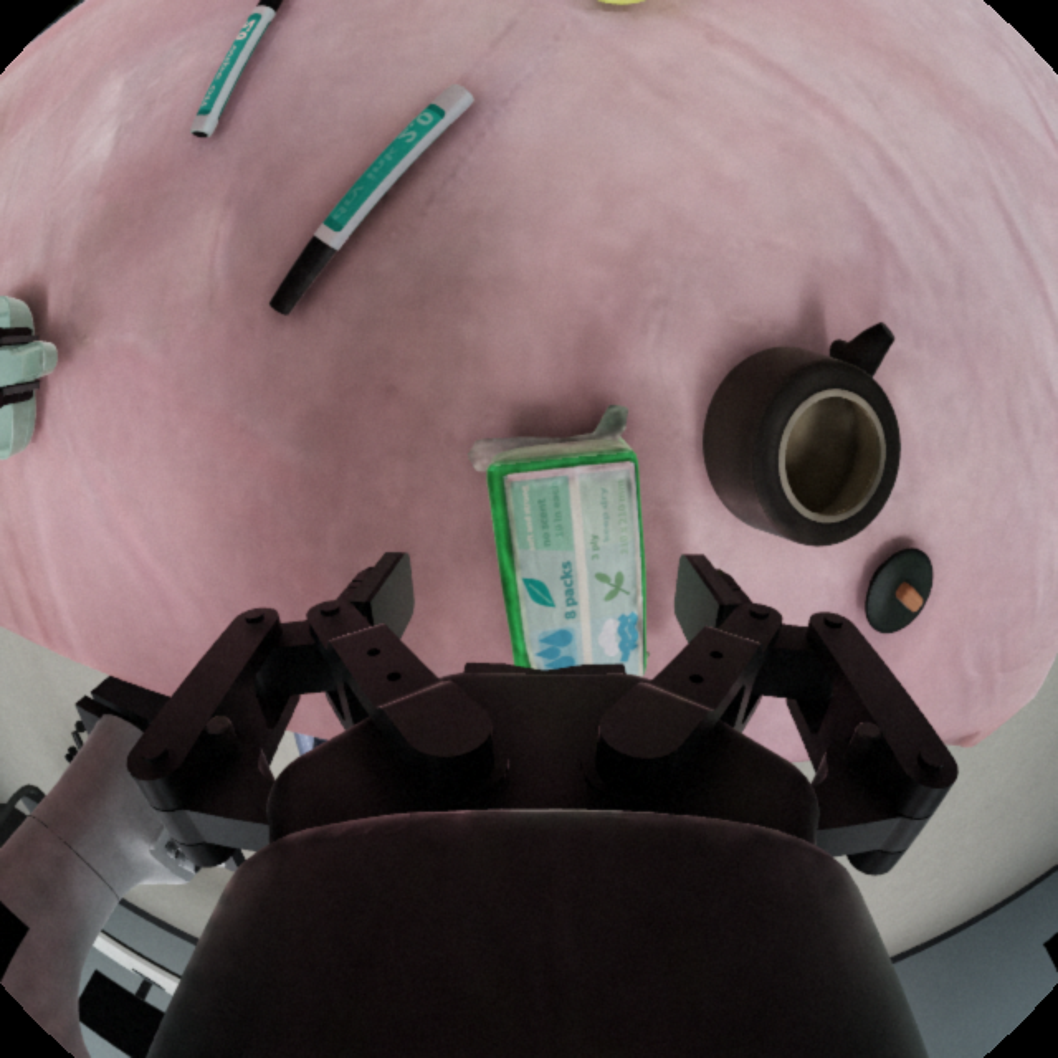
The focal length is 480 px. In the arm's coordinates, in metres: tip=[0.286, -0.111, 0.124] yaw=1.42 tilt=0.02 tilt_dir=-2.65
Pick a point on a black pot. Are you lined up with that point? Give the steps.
Black pot: at (771, 447)
Spot straight below the gripper: (545, 530)
Gap right in the picture ≈ 0.094 m
Gap up in the picture ≈ 0.039 m
Picture right, in the arm's axes = (cos(yaw), sin(yaw)) = (cos(1.42), sin(1.42)) = (0.150, 0.989)
Picture up, in the arm's axes = (-sin(yaw), cos(yaw)) = (-0.989, 0.150)
Move = gap right × picture right + gap up × picture up = 0.094 × (0.150, 0.989) + 0.039 × (-0.989, 0.150) = (-0.024, 0.099) m
New position = tip + move = (0.286, -0.111) + (-0.024, 0.099) = (0.262, -0.012) m
Distance to move = √((-0.024)² + 0.099²) = 0.102 m
Lined up (within 0.02 m)? 0.102 ≥ 0.02, so no
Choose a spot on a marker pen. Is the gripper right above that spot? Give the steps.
Marker pen: at (344, 212)
Spot straight below the gripper: (545, 530)
Gap right in the picture ≈ -0.100 m
Gap up in the picture ≈ 0.153 m
Picture right, in the arm's axes = (cos(yaw), sin(yaw)) = (cos(1.42), sin(1.42)) = (0.150, 0.989)
Picture up, in the arm's axes = (-sin(yaw), cos(yaw)) = (-0.989, 0.150)
Move = gap right × picture right + gap up × picture up = -0.100 × (0.150, 0.989) + 0.153 × (-0.989, 0.150) = (-0.166, -0.076) m
New position = tip + move = (0.286, -0.111) + (-0.166, -0.076) = (0.120, -0.187) m
Distance to move = √((-0.166)² + (-0.076)²) = 0.183 m
Lined up (within 0.02 m)? 0.183 ≥ 0.02, so no
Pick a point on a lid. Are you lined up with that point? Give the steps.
Lid: at (896, 584)
Spot straight below the gripper: (545, 530)
Gap right in the picture ≈ 0.221 m
Gap up in the picture ≈ -0.045 m
Picture right, in the arm's axes = (cos(yaw), sin(yaw)) = (cos(1.42), sin(1.42)) = (0.150, 0.989)
Picture up, in the arm's axes = (-sin(yaw), cos(yaw)) = (-0.989, 0.150)
Move = gap right × picture right + gap up × picture up = 0.221 × (0.150, 0.989) + (-0.045) × (-0.989, 0.150) = (0.078, 0.212) m
New position = tip + move = (0.286, -0.111) + (0.078, 0.212) = (0.364, 0.101) m
Distance to move = √(0.078² + 0.212²) = 0.226 m
Lined up (within 0.02 m)? 0.226 ≥ 0.02, so no
